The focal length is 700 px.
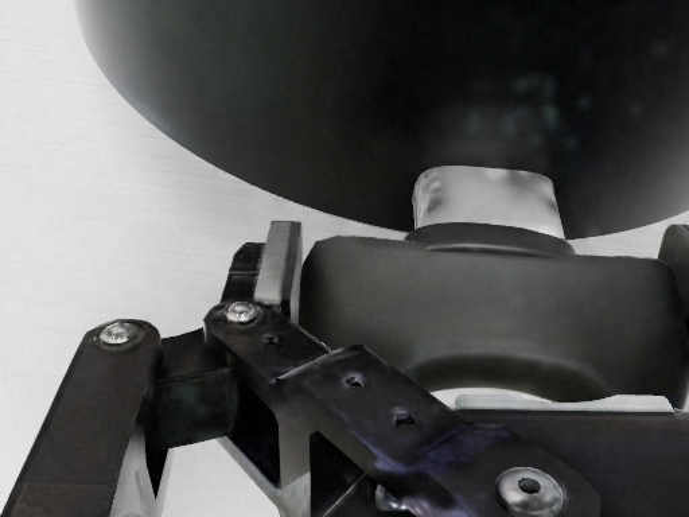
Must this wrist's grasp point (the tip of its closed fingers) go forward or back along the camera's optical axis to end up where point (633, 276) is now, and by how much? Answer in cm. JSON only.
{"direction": "back", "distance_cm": 2.5}

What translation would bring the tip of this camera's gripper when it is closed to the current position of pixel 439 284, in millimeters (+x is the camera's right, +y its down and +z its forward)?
(-12, 10, -30)

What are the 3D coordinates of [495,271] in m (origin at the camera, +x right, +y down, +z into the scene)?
(0.030, 0.003, 0.140)

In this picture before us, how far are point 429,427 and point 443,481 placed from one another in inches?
0.45

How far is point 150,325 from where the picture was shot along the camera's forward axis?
110 millimetres

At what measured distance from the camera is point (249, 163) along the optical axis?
172mm

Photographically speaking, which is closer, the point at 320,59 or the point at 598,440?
the point at 598,440

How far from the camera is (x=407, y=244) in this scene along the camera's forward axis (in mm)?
141

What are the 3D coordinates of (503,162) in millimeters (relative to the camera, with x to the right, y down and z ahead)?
(35, -21, 153)

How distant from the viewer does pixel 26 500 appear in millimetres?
78

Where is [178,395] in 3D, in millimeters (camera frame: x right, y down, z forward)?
(-26, 21, 108)

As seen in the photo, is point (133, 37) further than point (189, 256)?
No

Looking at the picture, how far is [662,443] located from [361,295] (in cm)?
6.3

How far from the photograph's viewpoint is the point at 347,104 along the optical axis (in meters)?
0.147

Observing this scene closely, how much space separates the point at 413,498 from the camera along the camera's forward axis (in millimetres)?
76

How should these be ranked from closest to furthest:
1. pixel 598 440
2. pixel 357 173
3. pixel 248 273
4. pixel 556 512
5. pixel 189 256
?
pixel 556 512 < pixel 598 440 < pixel 248 273 < pixel 357 173 < pixel 189 256

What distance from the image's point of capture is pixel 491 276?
14.0 cm

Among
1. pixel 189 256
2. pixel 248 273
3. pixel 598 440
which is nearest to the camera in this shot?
pixel 598 440

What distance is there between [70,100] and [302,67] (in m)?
0.182

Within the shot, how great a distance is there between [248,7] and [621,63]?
0.074 metres

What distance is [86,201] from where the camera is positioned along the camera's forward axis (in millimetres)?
276

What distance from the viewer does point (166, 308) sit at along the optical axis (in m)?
0.264

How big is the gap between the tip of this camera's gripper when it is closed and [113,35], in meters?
0.103

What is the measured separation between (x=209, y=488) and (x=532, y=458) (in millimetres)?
190

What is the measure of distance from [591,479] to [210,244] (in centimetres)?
21.0

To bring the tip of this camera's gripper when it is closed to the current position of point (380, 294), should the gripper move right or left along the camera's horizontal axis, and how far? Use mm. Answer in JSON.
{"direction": "left", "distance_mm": 24}

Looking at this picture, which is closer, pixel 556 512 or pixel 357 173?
pixel 556 512
